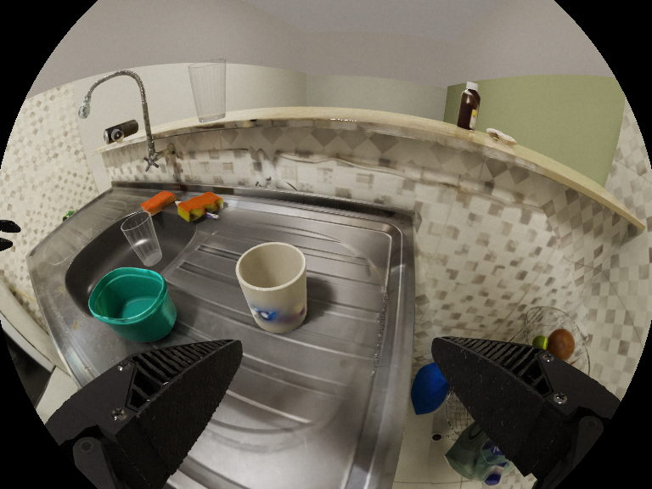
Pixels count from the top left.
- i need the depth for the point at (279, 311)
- 23.6 centimeters
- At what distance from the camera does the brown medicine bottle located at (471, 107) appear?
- 38.0 centimeters
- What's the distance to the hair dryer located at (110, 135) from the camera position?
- 51.3 centimeters
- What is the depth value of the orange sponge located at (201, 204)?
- 47.2 centimeters
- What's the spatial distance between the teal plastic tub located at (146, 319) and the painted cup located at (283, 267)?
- 18.9 centimeters
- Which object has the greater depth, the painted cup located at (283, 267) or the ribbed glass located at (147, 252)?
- the ribbed glass
